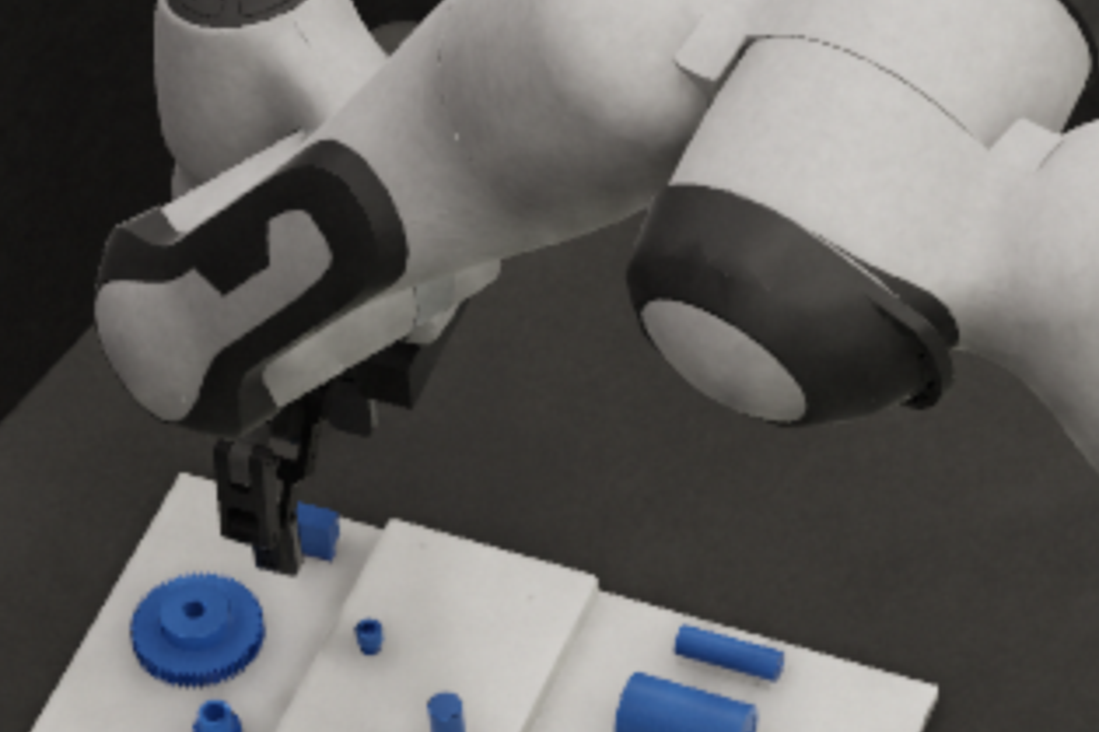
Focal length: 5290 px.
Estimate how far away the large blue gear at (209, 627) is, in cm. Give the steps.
Physical size ~ 6.2 cm
Edges: (133, 646), (262, 614)
Size in pixels = sqrt((262 - 133)**2 + (646 - 614)**2) = 133 px
Depth = focal length * physical size / size in pixels = 5290 * 6.2 / 133 = 246.6 cm
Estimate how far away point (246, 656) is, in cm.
245.2
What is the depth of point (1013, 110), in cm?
182.7
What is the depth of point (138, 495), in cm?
253.9
